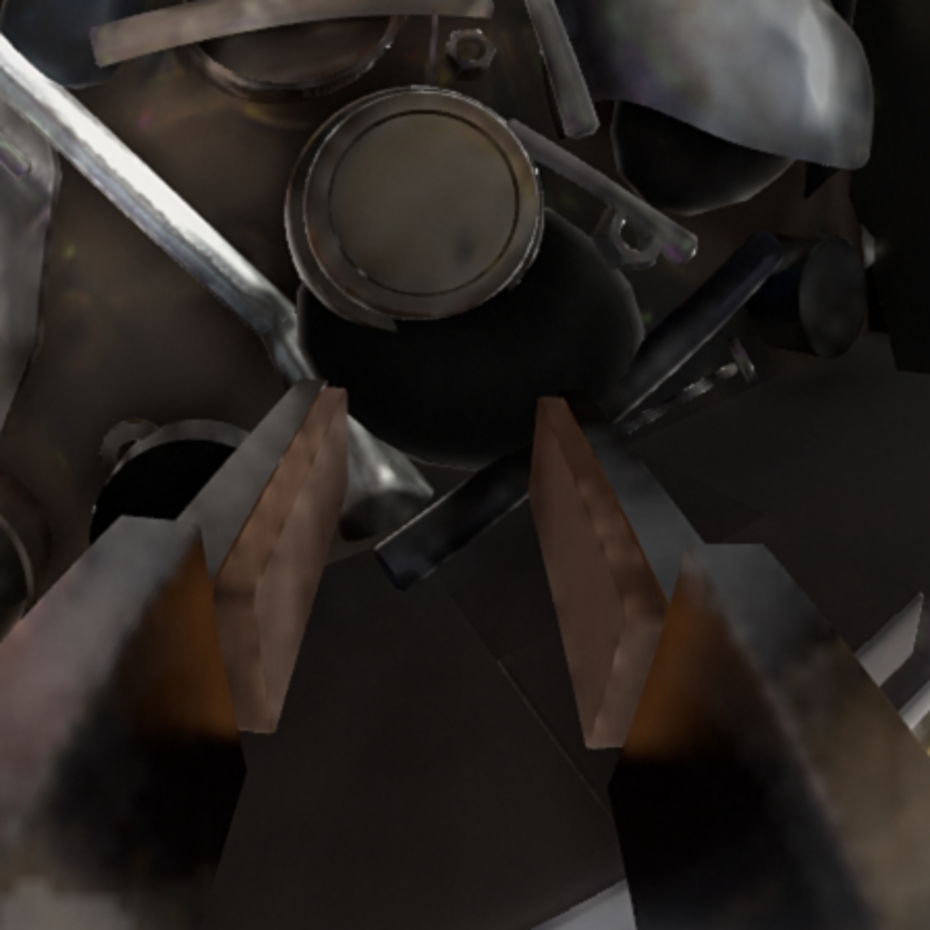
nearer jaws the curved metal band at column 625, row 23 vs the short metal cylinder at column 418, row 179:
short metal cylinder
the long silver metal bar at column 46, row 108 horizontal offset from tool tip (centimeters; count right as positive):
-6.6
forward gap from the gripper tips along the tool axis to the long silver metal bar at column 46, row 108 (centimeters):
1.5
